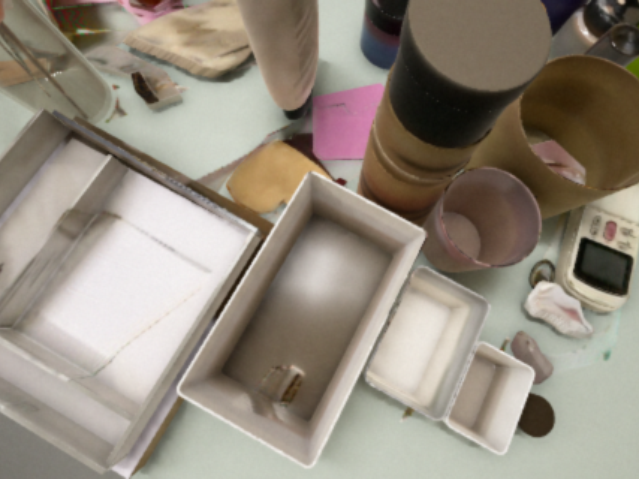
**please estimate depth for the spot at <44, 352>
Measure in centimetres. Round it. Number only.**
28

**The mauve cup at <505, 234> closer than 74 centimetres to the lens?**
Yes.

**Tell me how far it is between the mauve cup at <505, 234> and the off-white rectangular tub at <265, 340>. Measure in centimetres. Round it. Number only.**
22

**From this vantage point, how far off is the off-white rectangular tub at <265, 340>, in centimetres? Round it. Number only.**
31

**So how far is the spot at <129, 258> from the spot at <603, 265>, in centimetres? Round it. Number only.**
41

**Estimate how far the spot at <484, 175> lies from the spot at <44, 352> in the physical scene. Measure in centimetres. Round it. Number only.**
35

